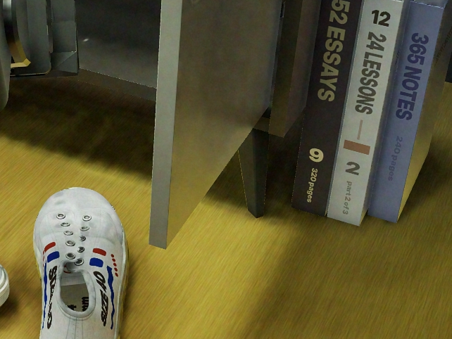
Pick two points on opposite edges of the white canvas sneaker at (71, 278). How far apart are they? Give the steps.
Physical size ≈ 8.4 cm
Opposite edges: (39, 278), (127, 278)
Size in the image = 127 - 39 = 88 px
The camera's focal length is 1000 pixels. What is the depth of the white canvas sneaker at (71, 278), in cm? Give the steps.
Depth = focal length * physical size / size in the image = 1000 * 8.4 / 88 = 95.5 cm
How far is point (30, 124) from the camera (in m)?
1.218
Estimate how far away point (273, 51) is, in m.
0.963
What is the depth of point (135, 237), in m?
1.039
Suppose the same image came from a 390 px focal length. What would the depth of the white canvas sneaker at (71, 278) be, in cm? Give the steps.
Depth = focal length * physical size / size in the image = 390 * 8.4 / 88 = 37.2 cm
